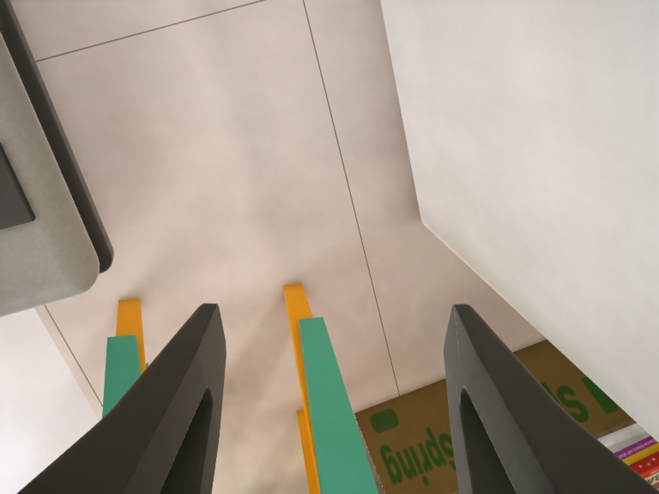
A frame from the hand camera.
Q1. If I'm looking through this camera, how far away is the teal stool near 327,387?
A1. About 829 mm

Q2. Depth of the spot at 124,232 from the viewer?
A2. About 990 mm

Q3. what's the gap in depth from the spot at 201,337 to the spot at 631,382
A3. About 477 mm

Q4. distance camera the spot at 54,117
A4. About 801 mm

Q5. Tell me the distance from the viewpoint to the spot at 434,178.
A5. About 938 mm

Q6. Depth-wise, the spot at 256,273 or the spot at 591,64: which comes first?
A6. The spot at 591,64

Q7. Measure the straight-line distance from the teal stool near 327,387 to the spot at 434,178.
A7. About 386 mm

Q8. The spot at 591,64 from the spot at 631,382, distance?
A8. About 320 mm

